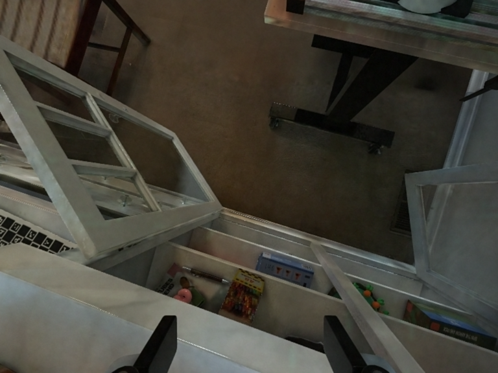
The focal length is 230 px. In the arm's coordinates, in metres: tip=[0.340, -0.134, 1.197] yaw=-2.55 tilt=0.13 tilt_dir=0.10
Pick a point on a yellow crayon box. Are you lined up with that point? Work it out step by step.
Yellow crayon box: at (242, 292)
Spot straight below the gripper: (273, 203)
Gap right in the image ≈ -0.060 m
Gap up in the image ≈ -0.155 m
Image right, in the arm's axes = (cos(yaw), sin(yaw)) = (cos(-2.55), sin(-2.55)) = (-0.830, -0.558)
Image up, in the arm's axes = (-sin(yaw), cos(yaw)) = (0.558, -0.830)
Move = gap right × image right + gap up × image up = -0.060 × (-0.830, -0.558) + (-0.155) × (0.558, -0.830) = (-0.037, 0.162) m
Goal = tip + move = (0.340, -0.134) + (-0.037, 0.162) = (0.303, 0.028) m
Length of the move = √((-0.037)² + 0.162²) = 0.166 m
Lined up (within 0.02 m)? 0.166 ≥ 0.02, so no
